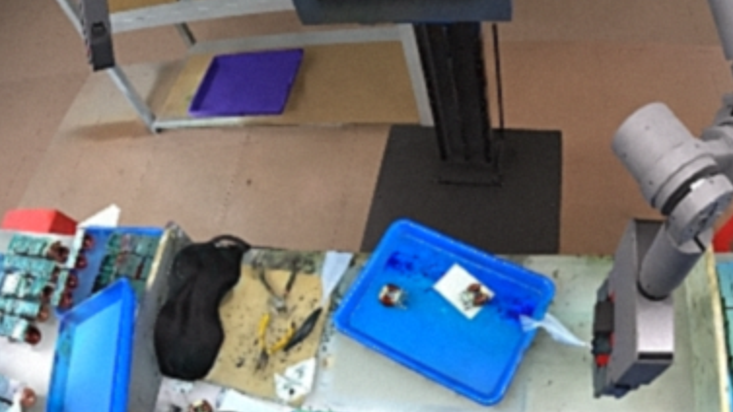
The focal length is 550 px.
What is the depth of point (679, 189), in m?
0.419
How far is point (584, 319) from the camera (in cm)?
90.8
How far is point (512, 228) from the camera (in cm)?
140.1
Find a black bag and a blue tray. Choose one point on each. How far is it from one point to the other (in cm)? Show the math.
Black bag: at (212, 267), depth ≈ 99.2 cm
Blue tray: at (411, 331), depth ≈ 94.3 cm
Difference across the image ≈ 39.5 cm
Depth difference = 99.2 − 94.3 = 4.9 cm
Straight-line distance = √(difference across the image² + depth difference²) = √(39.5² + 4.9²) = 39.8 cm
